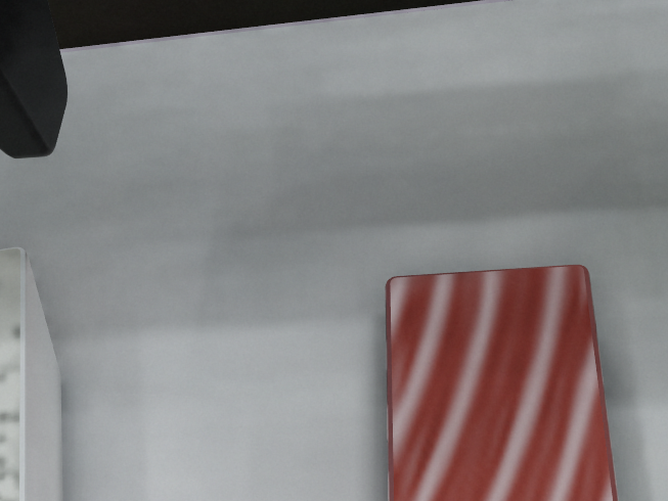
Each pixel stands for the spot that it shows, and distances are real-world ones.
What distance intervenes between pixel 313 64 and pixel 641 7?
0.050 meters

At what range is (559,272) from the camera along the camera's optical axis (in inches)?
9.33

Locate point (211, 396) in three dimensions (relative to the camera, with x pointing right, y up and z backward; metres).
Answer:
(-0.015, -0.018, -0.242)

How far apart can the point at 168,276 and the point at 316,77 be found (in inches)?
1.84

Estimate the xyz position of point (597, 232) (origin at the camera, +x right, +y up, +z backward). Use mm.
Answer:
(35, 2, -258)

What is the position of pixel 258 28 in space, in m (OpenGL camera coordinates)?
(-0.012, 0.035, -0.301)

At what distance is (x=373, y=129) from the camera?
27.9 cm

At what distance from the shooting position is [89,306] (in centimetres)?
25.6

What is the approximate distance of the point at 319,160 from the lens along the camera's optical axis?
0.902 feet

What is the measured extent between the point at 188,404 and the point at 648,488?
0.189ft

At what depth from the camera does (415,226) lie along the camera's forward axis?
26.2 centimetres

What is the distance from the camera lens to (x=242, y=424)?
0.237m

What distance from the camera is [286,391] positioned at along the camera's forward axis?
0.791ft

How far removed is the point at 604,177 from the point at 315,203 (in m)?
0.040

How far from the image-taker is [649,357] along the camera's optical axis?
0.786 feet

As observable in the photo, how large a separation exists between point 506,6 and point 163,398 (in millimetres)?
93

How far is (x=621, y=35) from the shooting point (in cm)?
29.0
